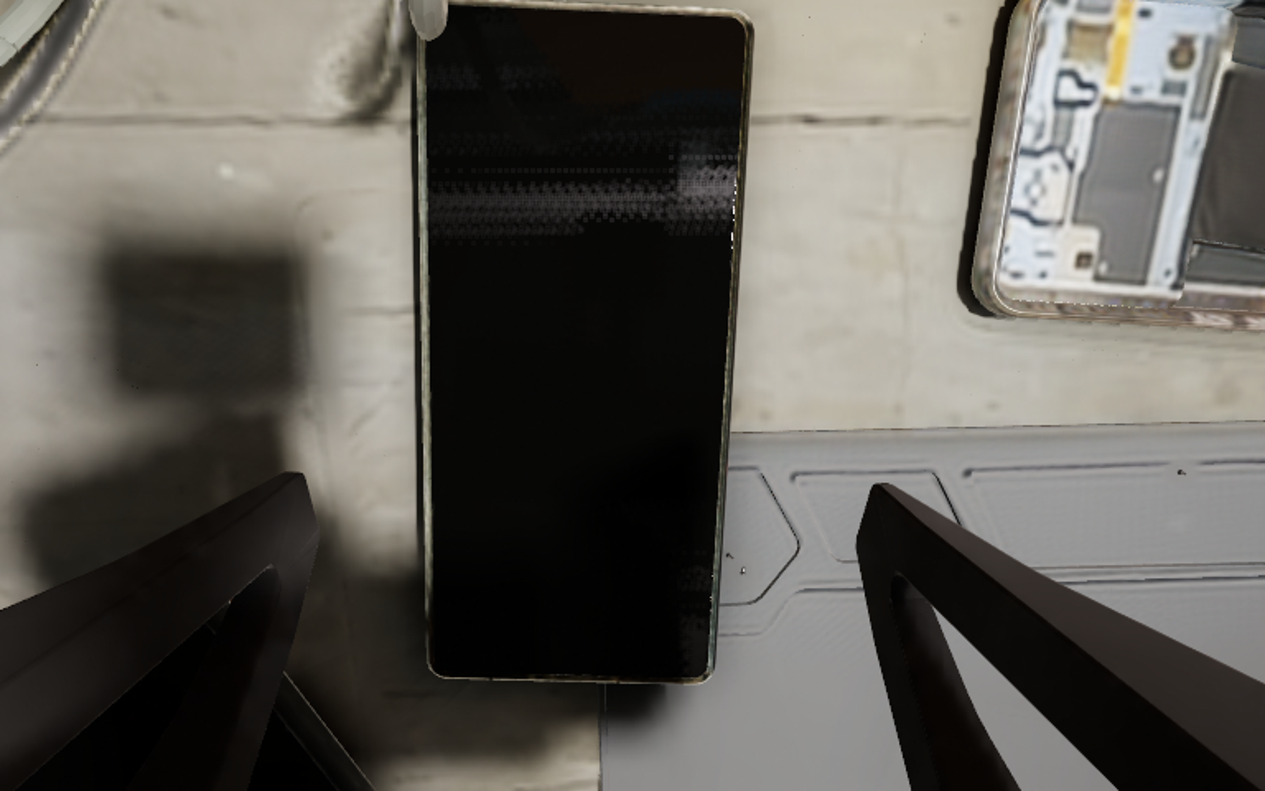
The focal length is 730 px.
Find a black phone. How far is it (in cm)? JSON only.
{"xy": [546, 177], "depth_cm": 17.0}
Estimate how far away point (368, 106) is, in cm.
17.7
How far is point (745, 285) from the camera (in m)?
0.189
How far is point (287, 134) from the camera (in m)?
0.178
